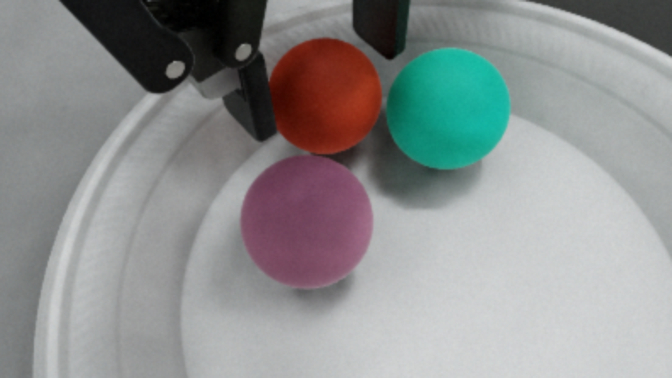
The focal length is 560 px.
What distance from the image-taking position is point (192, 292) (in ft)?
0.585

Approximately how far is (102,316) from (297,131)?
0.081 metres

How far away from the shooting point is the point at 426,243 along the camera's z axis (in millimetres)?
187

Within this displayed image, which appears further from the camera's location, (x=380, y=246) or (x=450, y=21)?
(x=450, y=21)

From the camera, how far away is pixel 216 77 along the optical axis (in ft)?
0.482

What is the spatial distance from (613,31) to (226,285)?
160mm

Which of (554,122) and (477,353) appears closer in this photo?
(477,353)

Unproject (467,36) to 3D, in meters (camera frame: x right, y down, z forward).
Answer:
(0.049, -0.058, 0.215)

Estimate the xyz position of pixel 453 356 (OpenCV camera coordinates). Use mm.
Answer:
(34, 49, 167)

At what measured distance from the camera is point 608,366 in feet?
0.540

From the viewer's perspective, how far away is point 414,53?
8.59 inches

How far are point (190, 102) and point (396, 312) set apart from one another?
0.100 m

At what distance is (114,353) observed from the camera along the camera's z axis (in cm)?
15.3

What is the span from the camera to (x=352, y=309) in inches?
6.90

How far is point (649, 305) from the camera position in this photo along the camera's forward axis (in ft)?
0.570

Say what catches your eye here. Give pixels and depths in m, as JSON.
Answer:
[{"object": "mauve ball", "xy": [331, 233], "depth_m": 0.150}, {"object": "red ball", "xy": [316, 77], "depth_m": 0.175}, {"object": "green ball", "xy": [438, 90], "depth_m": 0.171}]

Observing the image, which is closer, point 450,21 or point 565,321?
point 565,321
